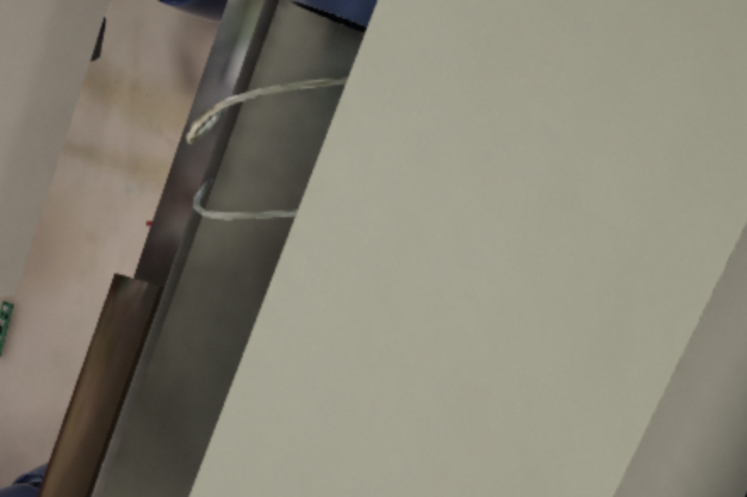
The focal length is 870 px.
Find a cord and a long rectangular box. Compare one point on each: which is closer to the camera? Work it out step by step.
Cord: pixel (194, 129), depth ≈ 46.7 cm
Long rectangular box: pixel (462, 256), depth ≈ 33.2 cm
Comparison: 33.2 < 46.7
Answer: long rectangular box
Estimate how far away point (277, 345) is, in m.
0.361
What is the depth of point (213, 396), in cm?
55.8
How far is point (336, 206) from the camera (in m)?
0.348
